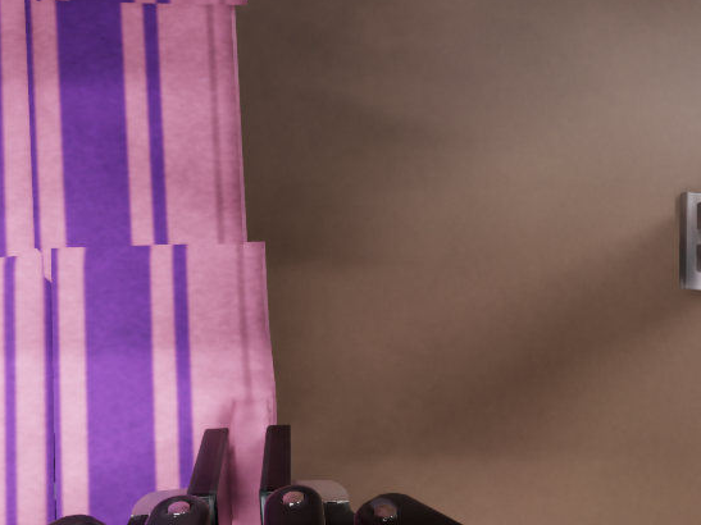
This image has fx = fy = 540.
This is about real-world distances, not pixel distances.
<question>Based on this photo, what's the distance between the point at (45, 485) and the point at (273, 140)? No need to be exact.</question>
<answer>18 centimetres.</answer>
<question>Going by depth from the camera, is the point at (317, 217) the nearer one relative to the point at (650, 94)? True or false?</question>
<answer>True.</answer>
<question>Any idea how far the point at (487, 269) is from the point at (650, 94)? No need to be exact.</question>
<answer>14 centimetres.</answer>
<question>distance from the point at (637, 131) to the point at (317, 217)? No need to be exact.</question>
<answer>19 centimetres.</answer>
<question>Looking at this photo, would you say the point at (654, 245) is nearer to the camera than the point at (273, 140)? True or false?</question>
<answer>False.</answer>
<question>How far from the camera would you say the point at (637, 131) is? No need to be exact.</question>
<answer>32 centimetres.</answer>
